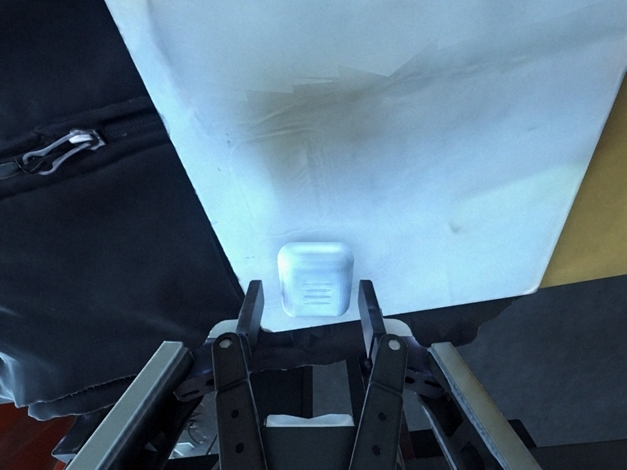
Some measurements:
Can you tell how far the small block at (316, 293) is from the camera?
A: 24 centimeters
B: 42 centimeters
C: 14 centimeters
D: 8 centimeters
C: 14 centimeters
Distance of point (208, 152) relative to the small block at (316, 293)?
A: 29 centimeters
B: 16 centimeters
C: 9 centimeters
C: 9 centimeters
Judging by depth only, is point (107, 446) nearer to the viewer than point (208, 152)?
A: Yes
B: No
A: Yes
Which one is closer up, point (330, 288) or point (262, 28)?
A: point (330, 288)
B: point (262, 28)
B: point (262, 28)
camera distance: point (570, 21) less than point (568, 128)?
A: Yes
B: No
A: Yes
